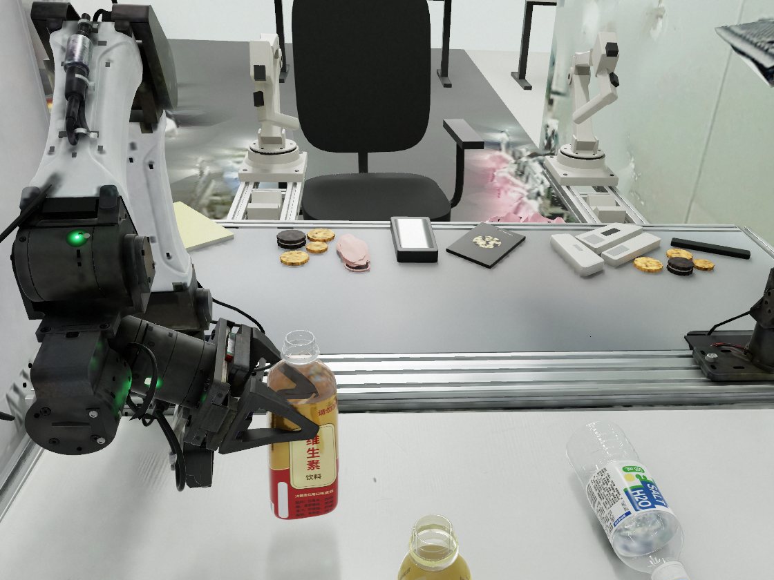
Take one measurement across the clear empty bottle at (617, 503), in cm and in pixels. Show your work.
Actual span ≈ 6.7 cm
Edge pixels: (596, 515), (656, 484)
Span in pixels = √((656 - 596)² + (515 - 484)²) = 68 px
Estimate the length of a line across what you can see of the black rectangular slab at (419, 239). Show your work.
Actual span ≈ 7.7 cm
Edge pixels: (392, 239), (435, 239)
Span in pixels = 435 - 392 = 43 px
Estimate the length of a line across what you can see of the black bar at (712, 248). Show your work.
Actual span ≈ 14.4 cm
Edge pixels: (671, 241), (750, 255)
Span in pixels = √((750 - 671)² + (255 - 241)²) = 80 px
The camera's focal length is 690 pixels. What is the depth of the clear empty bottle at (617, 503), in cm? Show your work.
Distance from the camera = focal length · actual span / span in pixels = 690 · 6.7 / 68 = 68.0 cm
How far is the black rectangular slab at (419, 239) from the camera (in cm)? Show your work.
Distance from the camera = focal length · actual span / span in pixels = 690 · 7.7 / 43 = 123.6 cm
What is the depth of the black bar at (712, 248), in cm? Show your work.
Distance from the camera = focal length · actual span / span in pixels = 690 · 14.4 / 80 = 124.2 cm
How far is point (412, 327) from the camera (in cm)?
102.2
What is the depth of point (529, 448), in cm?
82.6
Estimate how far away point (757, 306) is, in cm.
91.9
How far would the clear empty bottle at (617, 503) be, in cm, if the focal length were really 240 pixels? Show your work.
Distance from the camera = focal length · actual span / span in pixels = 240 · 6.7 / 68 = 23.6 cm
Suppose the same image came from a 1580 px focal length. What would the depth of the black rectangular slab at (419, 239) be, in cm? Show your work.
Distance from the camera = focal length · actual span / span in pixels = 1580 · 7.7 / 43 = 282.9 cm
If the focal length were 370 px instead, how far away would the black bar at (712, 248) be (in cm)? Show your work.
Distance from the camera = focal length · actual span / span in pixels = 370 · 14.4 / 80 = 66.6 cm
